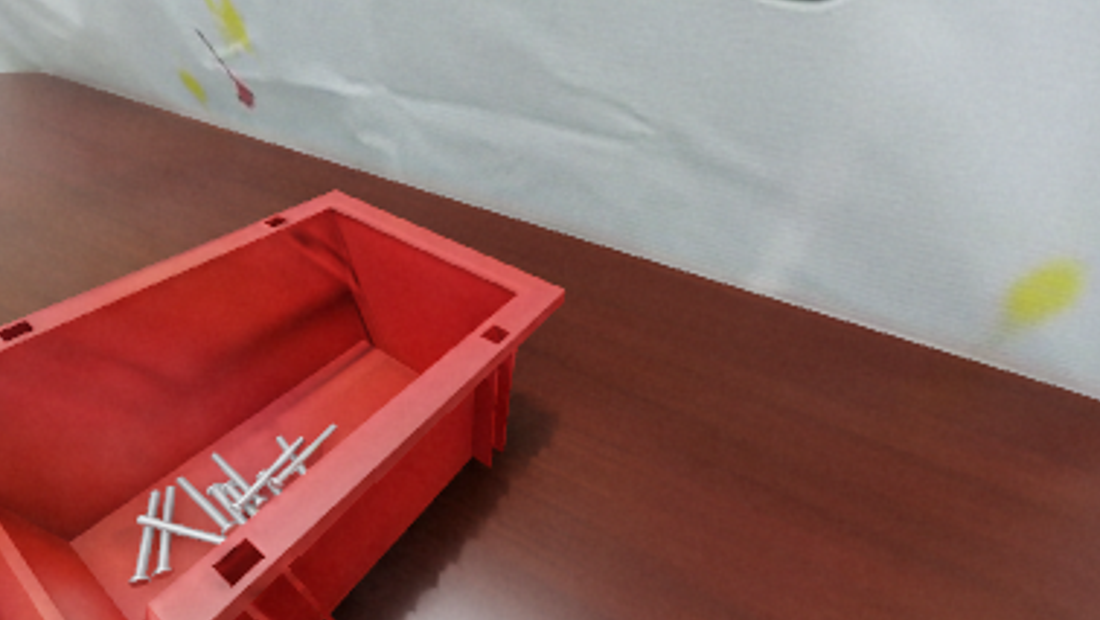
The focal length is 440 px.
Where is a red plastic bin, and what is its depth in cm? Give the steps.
Location: (16, 484)
Endpoints: (22, 317), (345, 595)
Apparent size = √((345 - 22)² + (595 - 317)²) = 426 px
Physical size ≈ 11.4 cm
Distance from the camera = focal length · physical size / apparent size = 440 · 11.4 / 426 = 11.8 cm
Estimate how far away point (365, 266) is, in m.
0.177
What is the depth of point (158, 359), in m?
0.140
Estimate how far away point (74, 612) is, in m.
0.106
